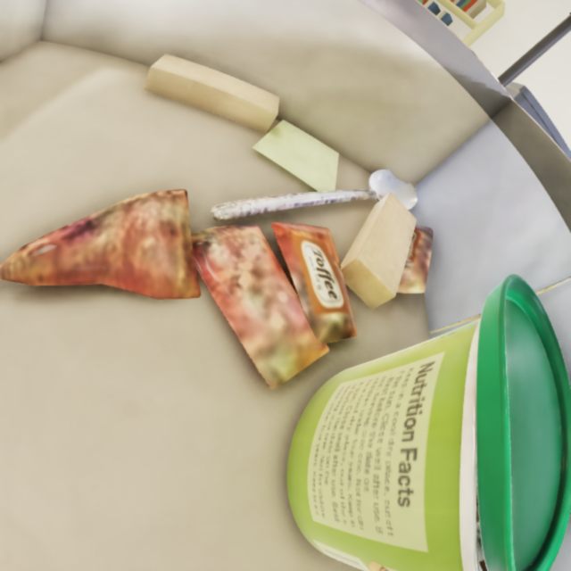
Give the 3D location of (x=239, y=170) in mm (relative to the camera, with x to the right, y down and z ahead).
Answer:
(-22, -54, 129)

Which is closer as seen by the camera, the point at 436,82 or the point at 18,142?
the point at 18,142

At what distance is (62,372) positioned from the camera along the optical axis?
0.202ft

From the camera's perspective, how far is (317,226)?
13.9 centimetres

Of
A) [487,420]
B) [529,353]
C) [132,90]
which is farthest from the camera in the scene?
[132,90]

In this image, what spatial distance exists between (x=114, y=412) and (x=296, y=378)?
0.198ft

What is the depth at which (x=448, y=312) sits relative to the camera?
0.144m

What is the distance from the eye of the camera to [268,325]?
0.093 metres

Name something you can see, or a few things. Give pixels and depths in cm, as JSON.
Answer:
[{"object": "wooden block", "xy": [244, 106], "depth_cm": 13.7}, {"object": "mottled red-orange wedge", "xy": [144, 248], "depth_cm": 8.1}, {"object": "sweet", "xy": [303, 243], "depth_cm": 11.5}, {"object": "teaspoon", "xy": [407, 194], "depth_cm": 19.8}, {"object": "sticky note", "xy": [315, 168], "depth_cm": 15.7}, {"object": "red wrapper", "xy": [268, 318], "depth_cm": 9.4}]

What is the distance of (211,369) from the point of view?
0.085m

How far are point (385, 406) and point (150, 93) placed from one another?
176 millimetres

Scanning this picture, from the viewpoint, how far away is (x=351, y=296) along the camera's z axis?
130mm

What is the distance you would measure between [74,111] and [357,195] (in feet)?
0.513

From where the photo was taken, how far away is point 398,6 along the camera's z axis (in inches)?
3.98

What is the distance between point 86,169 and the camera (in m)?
0.089

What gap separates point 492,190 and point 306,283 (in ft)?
0.420

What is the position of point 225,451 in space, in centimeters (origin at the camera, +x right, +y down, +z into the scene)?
(-1.8, 4.9, 7.6)

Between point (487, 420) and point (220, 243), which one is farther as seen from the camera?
point (220, 243)
